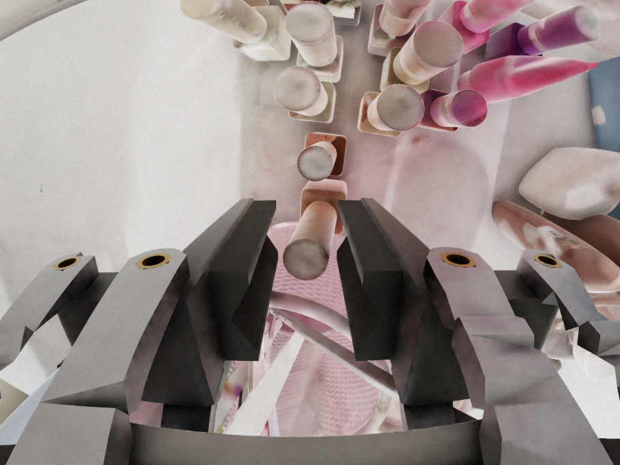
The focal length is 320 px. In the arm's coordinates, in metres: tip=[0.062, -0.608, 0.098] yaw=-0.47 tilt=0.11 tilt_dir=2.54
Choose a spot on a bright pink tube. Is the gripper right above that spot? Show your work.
Bright pink tube: pixel (494, 77)
Going straight down, the gripper lands at: (316, 205)
Gap right in the picture ~ 0.072 m
Gap up in the picture ~ 0.062 m
Picture right, in the arm's axes = (cos(yaw), sin(yaw)) = (cos(-0.47), sin(-0.47)) = (0.892, -0.453)
Picture up, in the arm's axes = (-sin(yaw), cos(yaw)) = (0.453, 0.892)
Move = gap right * picture right + gap up * picture up = 0.072 * (0.892, -0.453) + 0.062 * (0.453, 0.892) = (0.092, 0.023) m
Target = tip + move = (0.062, -0.608) + (0.092, 0.023) = (0.154, -0.585) m
Length of the move = sqrt(0.092**2 + 0.023**2) = 0.095 m
Lined up (within 0.02 m)? 0.095 >= 0.02, so no
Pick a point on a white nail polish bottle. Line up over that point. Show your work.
White nail polish bottle: pixel (322, 50)
Going straight down, the gripper lands at: (316, 205)
Gap right in the picture ~ 0.004 m
Gap up in the picture ~ 0.064 m
Picture right, in the arm's axes = (cos(yaw), sin(yaw)) = (cos(-0.47), sin(-0.47)) = (0.892, -0.453)
Picture up, in the arm's axes = (-sin(yaw), cos(yaw)) = (0.453, 0.892)
Move = gap right * picture right + gap up * picture up = 0.004 * (0.892, -0.453) + 0.064 * (0.453, 0.892) = (0.033, 0.055) m
Target = tip + move = (0.062, -0.608) + (0.033, 0.055) = (0.095, -0.553) m
Length of the move = sqrt(0.033**2 + 0.055**2) = 0.064 m
Lined up before moving (within 0.02 m)? 0.064 >= 0.02, so no
